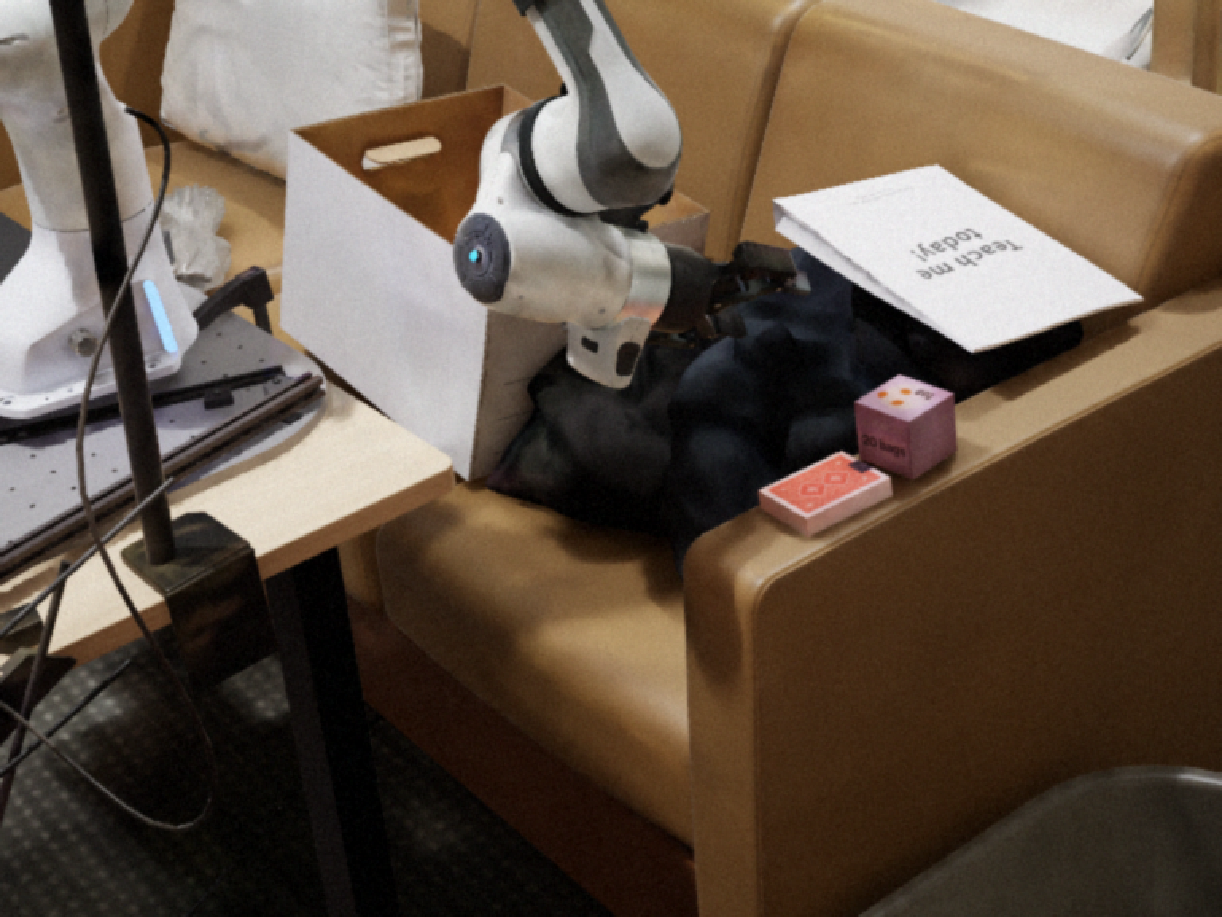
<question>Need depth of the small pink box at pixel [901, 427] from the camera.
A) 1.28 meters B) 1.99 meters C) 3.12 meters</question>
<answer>B)</answer>
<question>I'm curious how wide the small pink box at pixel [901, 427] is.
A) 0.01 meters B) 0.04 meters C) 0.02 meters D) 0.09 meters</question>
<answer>D)</answer>
